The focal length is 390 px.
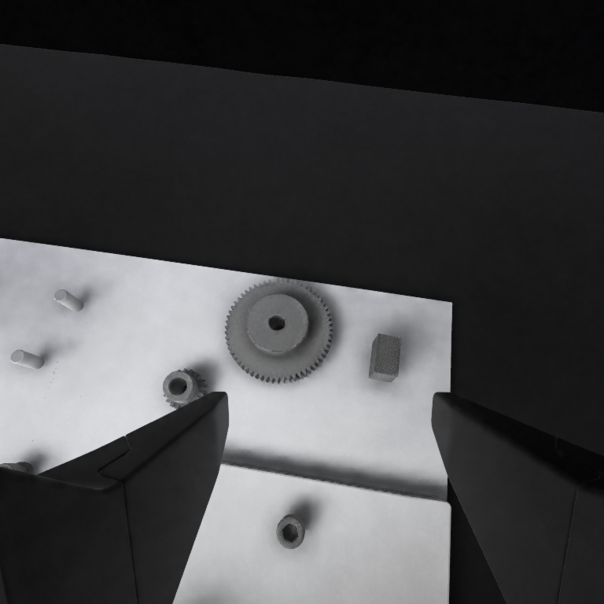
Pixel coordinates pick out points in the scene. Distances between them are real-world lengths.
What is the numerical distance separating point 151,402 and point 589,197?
0.32 metres

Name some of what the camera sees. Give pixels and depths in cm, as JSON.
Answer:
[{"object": "large grey gear", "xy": [271, 351], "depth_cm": 21.3}, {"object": "rectangular plug", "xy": [383, 362], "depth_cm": 20.4}, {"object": "small grey fastener", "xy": [295, 528], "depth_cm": 18.0}, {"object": "small grey gear", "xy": [195, 391], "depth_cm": 21.2}]

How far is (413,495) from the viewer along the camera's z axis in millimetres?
203

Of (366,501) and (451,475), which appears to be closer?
(451,475)

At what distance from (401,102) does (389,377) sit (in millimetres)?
226

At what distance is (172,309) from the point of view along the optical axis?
0.803 ft

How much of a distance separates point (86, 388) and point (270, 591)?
14.6cm

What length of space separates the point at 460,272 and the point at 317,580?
0.19m

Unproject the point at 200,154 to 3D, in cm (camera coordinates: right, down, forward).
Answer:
(-7.6, -11.0, 29.5)

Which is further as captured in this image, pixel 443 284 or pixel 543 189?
pixel 543 189

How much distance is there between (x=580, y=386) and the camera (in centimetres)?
23.0

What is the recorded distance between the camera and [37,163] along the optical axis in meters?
0.29

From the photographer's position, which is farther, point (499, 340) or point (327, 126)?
point (327, 126)

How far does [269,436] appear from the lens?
217 millimetres

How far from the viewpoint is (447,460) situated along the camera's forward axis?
0.317 feet

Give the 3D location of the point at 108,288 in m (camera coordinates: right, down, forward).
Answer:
(-0.123, -0.009, 0.250)

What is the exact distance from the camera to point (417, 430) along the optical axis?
0.22 meters

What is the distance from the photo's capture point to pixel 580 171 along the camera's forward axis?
0.28m
